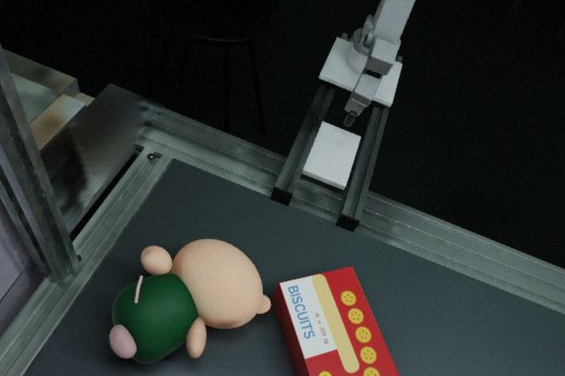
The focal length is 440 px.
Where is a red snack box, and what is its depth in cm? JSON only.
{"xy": [342, 357], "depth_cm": 50.4}
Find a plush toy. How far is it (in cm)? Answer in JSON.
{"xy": [153, 309], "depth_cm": 44.4}
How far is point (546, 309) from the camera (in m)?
0.685
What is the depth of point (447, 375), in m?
0.579
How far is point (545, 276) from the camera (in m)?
0.726
